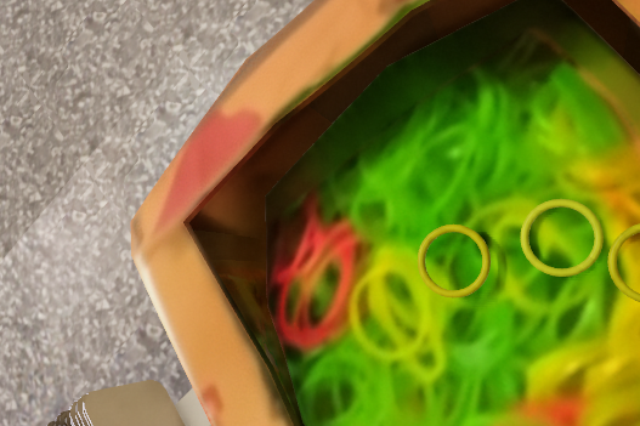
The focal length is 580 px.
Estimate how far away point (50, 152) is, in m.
1.216
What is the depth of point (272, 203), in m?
0.180
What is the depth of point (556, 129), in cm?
14.5
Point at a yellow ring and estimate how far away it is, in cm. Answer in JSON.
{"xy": [474, 284], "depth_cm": 14.6}
